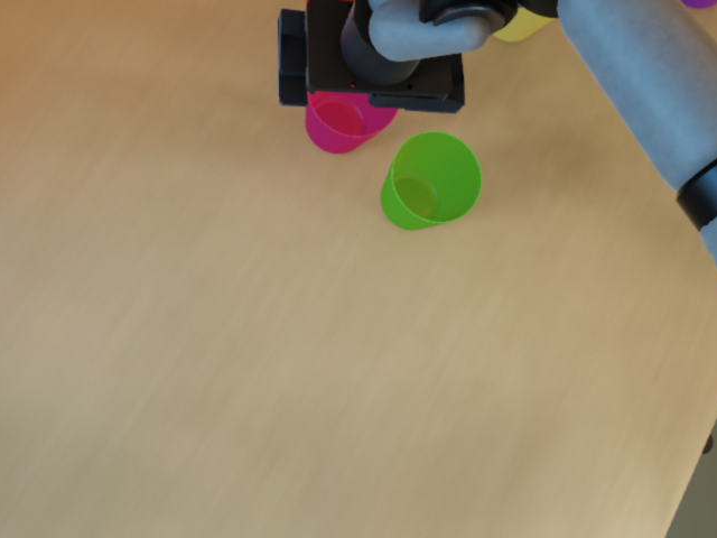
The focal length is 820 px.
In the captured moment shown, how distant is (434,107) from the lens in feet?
1.954

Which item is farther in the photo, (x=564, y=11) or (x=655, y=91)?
(x=564, y=11)

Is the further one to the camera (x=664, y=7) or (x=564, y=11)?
(x=564, y=11)

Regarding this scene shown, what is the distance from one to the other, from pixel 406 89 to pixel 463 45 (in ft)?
0.329

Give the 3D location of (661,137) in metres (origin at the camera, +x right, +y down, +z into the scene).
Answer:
(0.149, -0.065, 0.398)

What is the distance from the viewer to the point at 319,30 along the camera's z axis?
561 millimetres

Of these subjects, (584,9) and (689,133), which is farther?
(584,9)

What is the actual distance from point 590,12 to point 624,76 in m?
0.038

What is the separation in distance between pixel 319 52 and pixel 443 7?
0.401ft

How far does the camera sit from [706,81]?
15.19 inches

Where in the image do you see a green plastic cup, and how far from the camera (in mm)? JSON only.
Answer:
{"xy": [438, 167], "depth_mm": 721}

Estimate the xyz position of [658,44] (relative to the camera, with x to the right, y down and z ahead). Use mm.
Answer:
(146, -109, 395)

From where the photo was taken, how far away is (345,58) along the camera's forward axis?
1.831 feet

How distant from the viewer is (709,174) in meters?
0.383

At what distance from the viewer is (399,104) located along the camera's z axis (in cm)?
59.0

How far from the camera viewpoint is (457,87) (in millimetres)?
594

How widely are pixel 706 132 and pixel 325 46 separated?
272 millimetres

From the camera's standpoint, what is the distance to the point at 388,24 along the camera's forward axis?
1.631 feet
